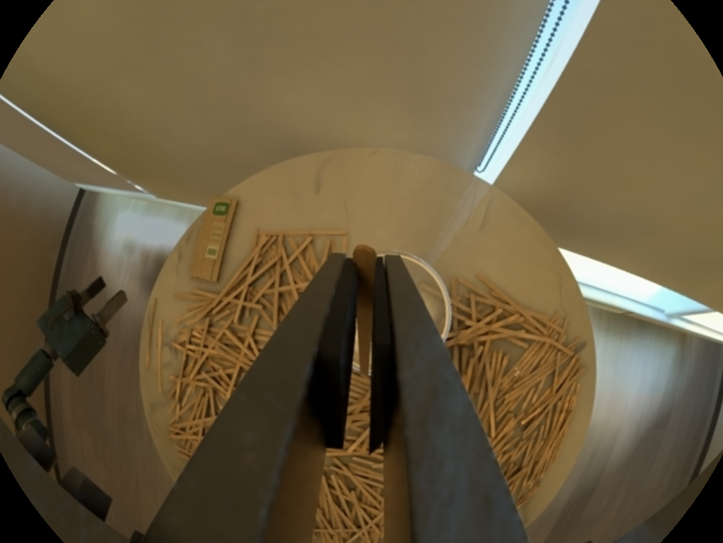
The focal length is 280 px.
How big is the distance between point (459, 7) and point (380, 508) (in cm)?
59.8

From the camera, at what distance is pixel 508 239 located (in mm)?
369

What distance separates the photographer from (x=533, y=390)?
32.5cm

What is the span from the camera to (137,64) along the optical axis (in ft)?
0.837

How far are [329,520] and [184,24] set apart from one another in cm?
71.5

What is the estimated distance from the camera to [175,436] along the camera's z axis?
35.2cm

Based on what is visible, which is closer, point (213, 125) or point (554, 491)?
point (554, 491)

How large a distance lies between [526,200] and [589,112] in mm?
226

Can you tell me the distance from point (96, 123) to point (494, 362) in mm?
1046

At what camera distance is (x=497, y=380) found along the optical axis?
1.090ft

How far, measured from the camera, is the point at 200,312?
0.394 meters

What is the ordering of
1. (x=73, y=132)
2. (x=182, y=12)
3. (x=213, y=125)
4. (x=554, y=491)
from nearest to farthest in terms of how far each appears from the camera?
1. (x=182, y=12)
2. (x=554, y=491)
3. (x=213, y=125)
4. (x=73, y=132)

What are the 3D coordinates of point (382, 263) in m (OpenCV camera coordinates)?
(0.005, -0.002, 0.066)

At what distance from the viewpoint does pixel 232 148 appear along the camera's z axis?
1.715 ft

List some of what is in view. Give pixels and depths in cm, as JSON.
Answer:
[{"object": "tan stick pack", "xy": [218, 233], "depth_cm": 40.7}]

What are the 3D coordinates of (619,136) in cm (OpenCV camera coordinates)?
(28.9, -14.9, 19.2)

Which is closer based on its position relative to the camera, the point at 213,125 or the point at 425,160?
the point at 425,160

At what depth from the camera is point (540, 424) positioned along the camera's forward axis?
1.035ft
